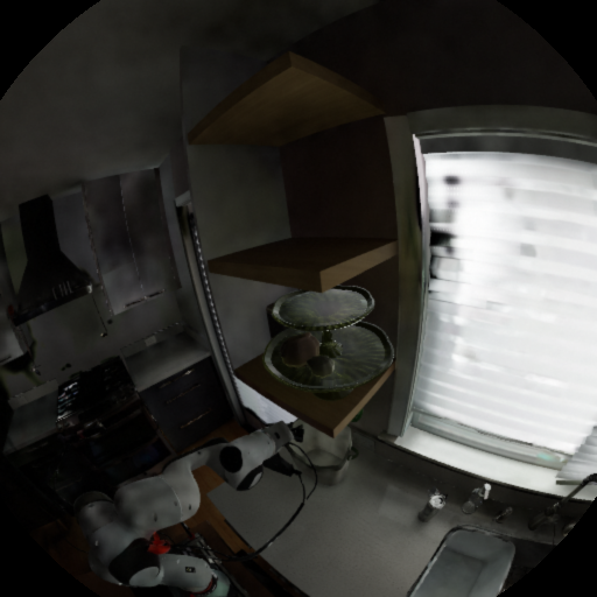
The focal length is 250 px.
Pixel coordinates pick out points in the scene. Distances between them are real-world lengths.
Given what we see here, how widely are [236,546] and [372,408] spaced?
4.848 ft

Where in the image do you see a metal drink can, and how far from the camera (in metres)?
[434, 507], 0.479 metres

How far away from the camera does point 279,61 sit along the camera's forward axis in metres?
0.252

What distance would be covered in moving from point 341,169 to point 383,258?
288 millimetres

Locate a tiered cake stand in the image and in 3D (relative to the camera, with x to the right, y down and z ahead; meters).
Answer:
(322, 309), at (0.049, 0.023, 0.505)

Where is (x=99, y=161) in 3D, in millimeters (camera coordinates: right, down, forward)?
(-1235, -851, 1009)

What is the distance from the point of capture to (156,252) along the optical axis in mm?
1759

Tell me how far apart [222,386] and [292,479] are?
142.3 centimetres

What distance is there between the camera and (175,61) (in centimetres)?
45.2

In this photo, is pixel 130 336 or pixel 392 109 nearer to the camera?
pixel 392 109

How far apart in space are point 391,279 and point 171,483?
0.693m

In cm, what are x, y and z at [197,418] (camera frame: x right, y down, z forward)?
(-88.1, 104.4, 185.9)

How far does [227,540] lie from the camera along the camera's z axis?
3.530 ft

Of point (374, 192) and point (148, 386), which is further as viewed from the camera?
point (148, 386)

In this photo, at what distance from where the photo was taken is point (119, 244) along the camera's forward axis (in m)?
1.510

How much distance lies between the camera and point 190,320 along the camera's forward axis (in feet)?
6.915

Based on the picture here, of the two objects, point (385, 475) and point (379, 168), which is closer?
point (379, 168)

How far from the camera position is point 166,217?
176.2cm

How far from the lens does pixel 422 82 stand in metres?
0.351
